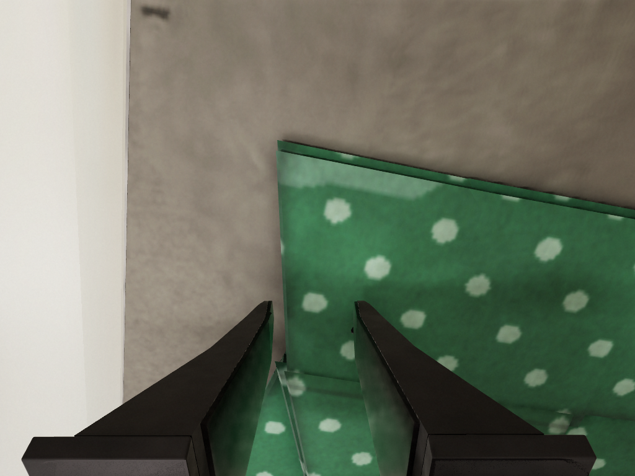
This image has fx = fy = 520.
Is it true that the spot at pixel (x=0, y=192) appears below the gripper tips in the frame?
Nope

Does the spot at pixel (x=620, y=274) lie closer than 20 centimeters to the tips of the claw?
Yep

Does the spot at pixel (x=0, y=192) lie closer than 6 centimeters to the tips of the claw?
Nope

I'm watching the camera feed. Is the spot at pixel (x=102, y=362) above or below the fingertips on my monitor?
Below

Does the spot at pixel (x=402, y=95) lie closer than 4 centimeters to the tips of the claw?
Nope

